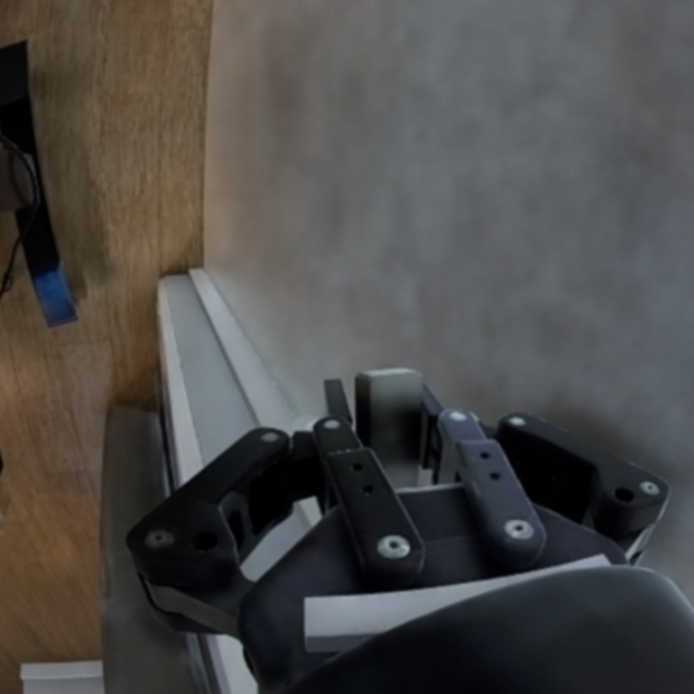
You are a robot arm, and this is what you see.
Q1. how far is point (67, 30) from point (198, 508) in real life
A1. About 1.071 metres

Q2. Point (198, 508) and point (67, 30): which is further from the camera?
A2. Point (67, 30)

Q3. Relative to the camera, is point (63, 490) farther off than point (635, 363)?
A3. Yes

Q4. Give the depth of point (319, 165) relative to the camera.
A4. About 0.310 metres

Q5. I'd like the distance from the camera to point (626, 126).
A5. About 0.101 metres

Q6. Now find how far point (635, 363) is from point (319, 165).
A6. About 0.269 metres

